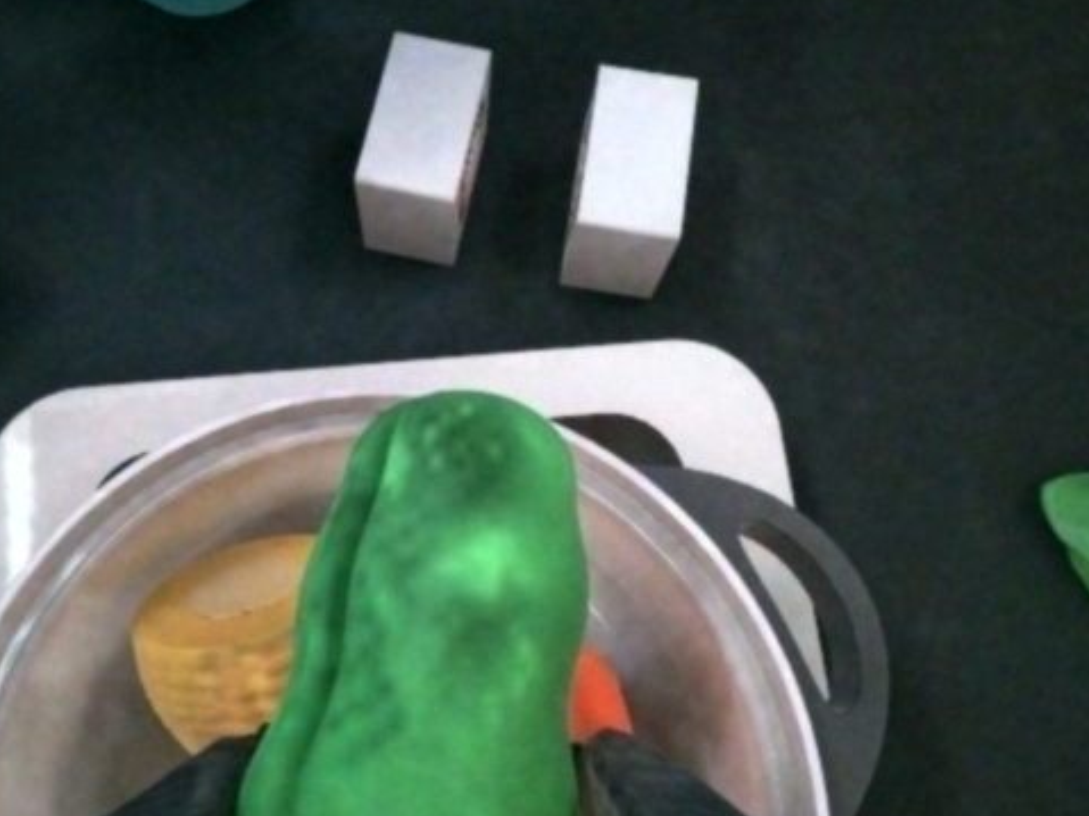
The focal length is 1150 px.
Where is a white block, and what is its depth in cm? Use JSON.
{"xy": [410, 114], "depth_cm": 23.7}
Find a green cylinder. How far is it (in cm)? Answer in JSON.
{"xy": [471, 492], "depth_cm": 10.6}
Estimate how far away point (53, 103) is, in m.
0.280
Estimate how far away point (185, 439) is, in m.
0.160
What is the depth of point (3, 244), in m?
0.268
